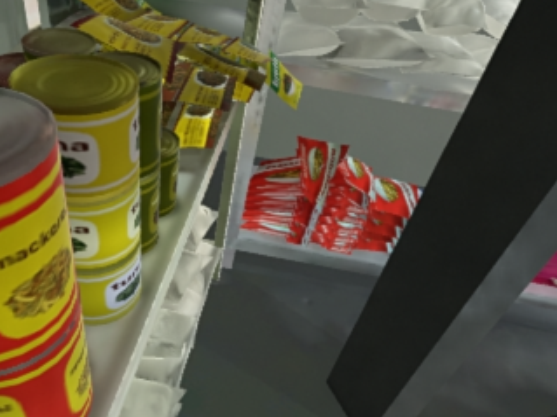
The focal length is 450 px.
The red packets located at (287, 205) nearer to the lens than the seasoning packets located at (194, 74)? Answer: no
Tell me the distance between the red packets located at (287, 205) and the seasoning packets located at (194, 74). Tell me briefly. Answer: roughly 56.3 centimetres
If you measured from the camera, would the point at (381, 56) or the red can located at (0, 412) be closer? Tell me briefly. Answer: The red can located at (0, 412), it seems.
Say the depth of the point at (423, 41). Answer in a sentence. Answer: It's 94.4 centimetres away.
